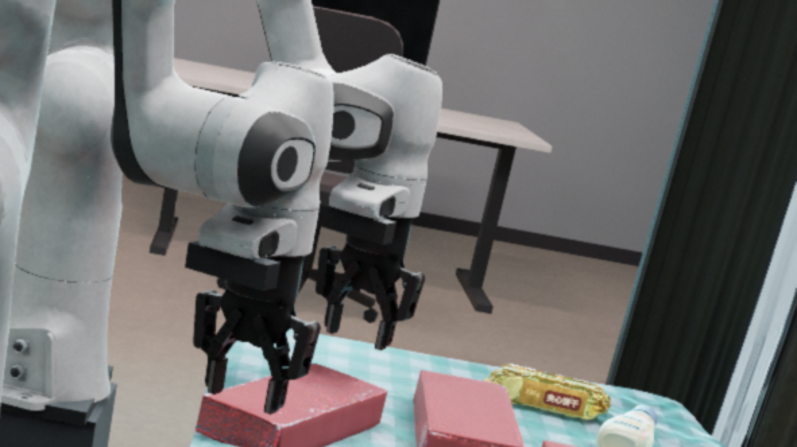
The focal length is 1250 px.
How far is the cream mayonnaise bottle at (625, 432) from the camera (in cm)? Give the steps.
Actual size ≈ 7.0 cm
Endpoints: (601, 426), (653, 439)
Size in the image = √((653 − 601)² + (439 − 426)²) = 54 px
Depth = focal length × actual size / size in the image = 1250 × 7.0 / 54 = 162.0 cm
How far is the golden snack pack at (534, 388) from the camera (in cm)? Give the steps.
Actual size ≈ 17.5 cm
Endpoints: (488, 378), (610, 406)
Size in the image = √((610 − 488)² + (406 − 378)²) = 125 px
Depth = focal length × actual size / size in the image = 1250 × 17.5 / 125 = 175.0 cm
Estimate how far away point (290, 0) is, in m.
1.461
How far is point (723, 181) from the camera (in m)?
2.214
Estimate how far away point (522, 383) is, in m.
1.729
